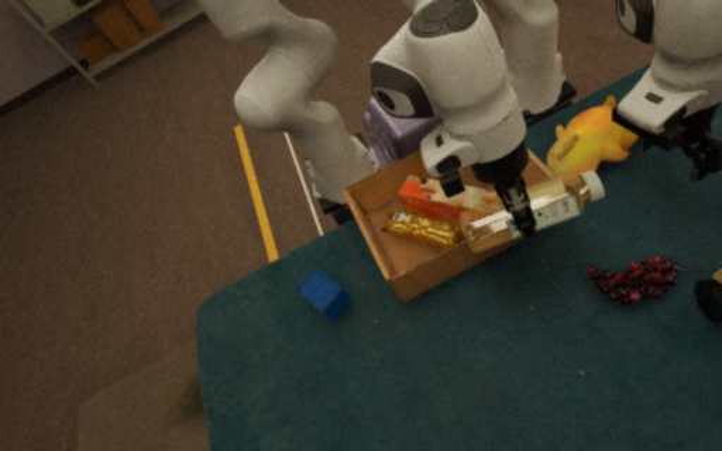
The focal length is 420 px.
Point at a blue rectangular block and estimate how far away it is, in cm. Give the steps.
Position in the image: (313, 288)
Opposite edges: (303, 276), (343, 310)
Apparent size = √((343 - 303)² + (310 - 276)²) = 52 px
Real size ≈ 11.3 cm
Distance from the camera = focal length · real size / apparent size = 420 · 11.3 / 52 = 91.3 cm
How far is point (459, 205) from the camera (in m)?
0.844
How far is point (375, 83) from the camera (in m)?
0.517
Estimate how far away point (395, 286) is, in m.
0.804
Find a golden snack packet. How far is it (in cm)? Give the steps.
Position in the image: (416, 229)
Opposite edges: (420, 245), (427, 217)
Apparent size = √((427 - 420)² + (245 - 217)²) = 29 px
Real size ≈ 6.0 cm
Distance from the camera = focal length · real size / apparent size = 420 · 6.0 / 29 = 86.9 cm
